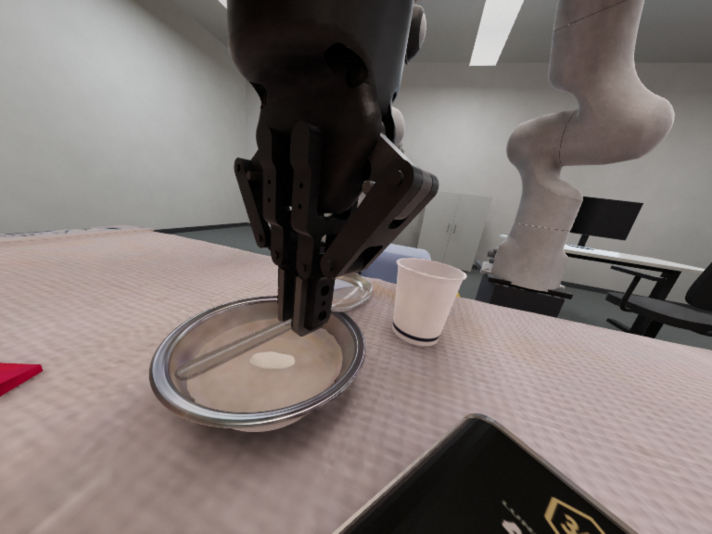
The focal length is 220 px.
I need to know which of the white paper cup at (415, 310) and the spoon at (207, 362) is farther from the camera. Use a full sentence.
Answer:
Between the white paper cup at (415, 310) and the spoon at (207, 362), the one lying at greater depth is the white paper cup.
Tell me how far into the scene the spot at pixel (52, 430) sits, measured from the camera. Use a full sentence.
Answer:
In camera coordinates, the spot at pixel (52, 430) has a depth of 12.5 cm.
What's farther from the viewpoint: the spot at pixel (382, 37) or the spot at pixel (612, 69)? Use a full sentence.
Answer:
Between the spot at pixel (382, 37) and the spot at pixel (612, 69), the more distant from the lens is the spot at pixel (612, 69).
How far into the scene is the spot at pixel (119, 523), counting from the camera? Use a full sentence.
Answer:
From the viewpoint of this photo, the spot at pixel (119, 523) is 9.6 cm away.
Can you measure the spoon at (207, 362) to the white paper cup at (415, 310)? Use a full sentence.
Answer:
The segment joining the spoon at (207, 362) and the white paper cup at (415, 310) has a length of 19.1 cm.
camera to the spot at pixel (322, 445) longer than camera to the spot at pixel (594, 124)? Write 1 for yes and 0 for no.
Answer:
0
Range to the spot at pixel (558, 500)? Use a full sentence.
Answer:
The spot at pixel (558, 500) is at a depth of 8.5 cm.
